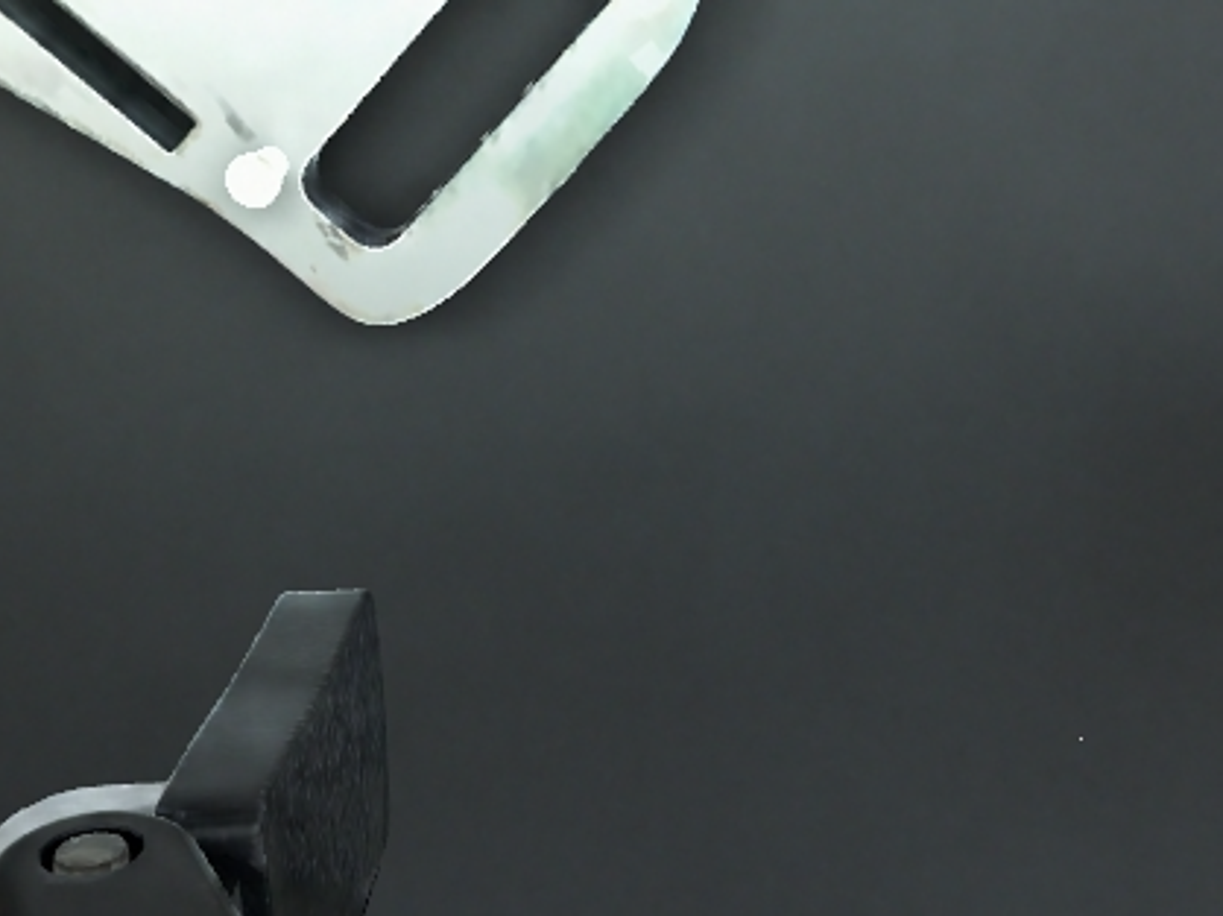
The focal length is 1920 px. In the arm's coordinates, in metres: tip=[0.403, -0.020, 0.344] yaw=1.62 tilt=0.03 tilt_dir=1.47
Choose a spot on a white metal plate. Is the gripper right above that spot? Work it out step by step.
White metal plate: pixel (326, 59)
Where the gripper would land: (743, 52)
Offset right in the image ~ -0.100 m
Offset up in the image ~ 0.001 m
Image right, in the arm's axes = (cos(yaw), sin(yaw)) = (cos(1.62), sin(1.62)) = (-0.049, 0.999)
Image up, in the arm's axes = (-sin(yaw), cos(yaw)) = (-0.999, -0.049)
Move = offset right * image right + offset up * image up = -0.100 * (-0.049, 0.999) + 0.001 * (-0.999, -0.049) = (0.004, -0.100) m
Goal = tip + move = (0.403, -0.020) + (0.004, -0.100) = (0.407, -0.120) m
Length of the move = sqrt(0.004**2 + (-0.100)**2) = 0.100 m
Lined up (within 0.02 m)? 0.100 >= 0.02, so no
